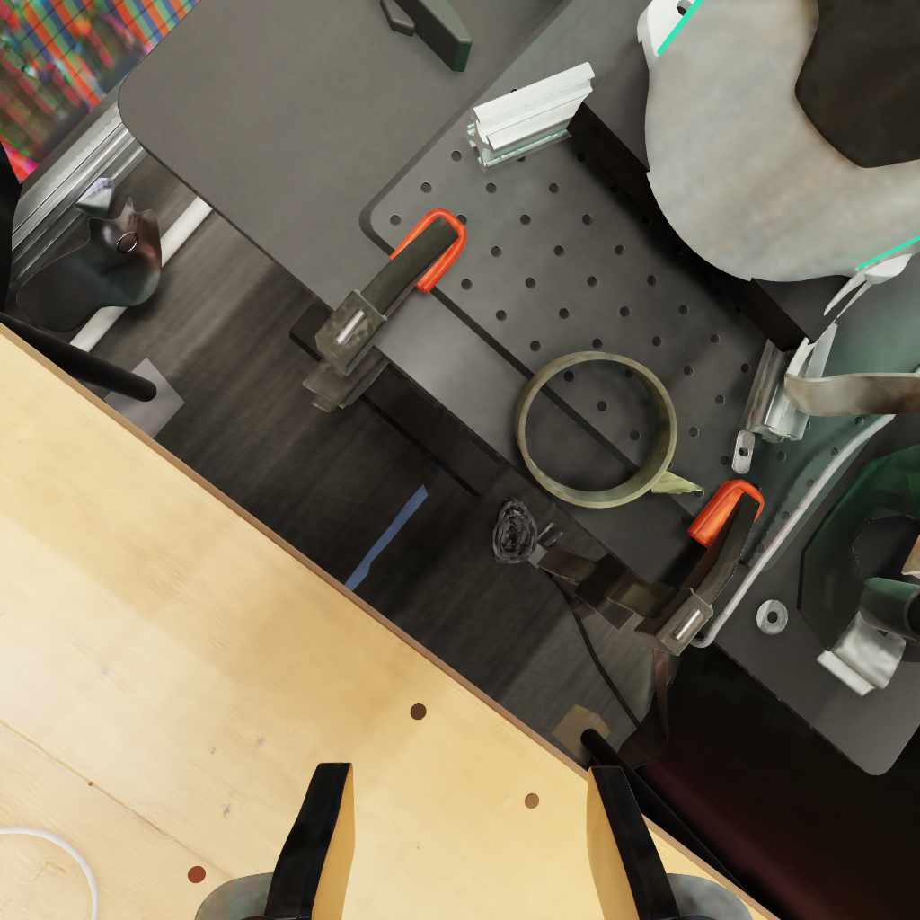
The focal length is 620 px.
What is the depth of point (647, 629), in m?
0.337
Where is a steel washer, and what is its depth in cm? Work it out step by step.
Position in the image: (759, 617)
Edge pixels: (771, 599), (771, 635)
Apparent size = 635 - 599 = 36 px
True size ~ 2.2 cm
Distance = focal length * true size / apparent size = 620 * 2.2 / 36 = 37.9 cm
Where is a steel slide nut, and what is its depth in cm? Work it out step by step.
Position in the image: (743, 466)
Edge pixels: (737, 473), (745, 430)
Apparent size = sqrt((745 - 737)**2 + (473 - 430)**2) = 44 px
True size ~ 2.6 cm
Distance = focal length * true size / apparent size = 620 * 2.6 / 44 = 36.6 cm
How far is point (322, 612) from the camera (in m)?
0.322
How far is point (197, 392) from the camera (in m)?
1.132
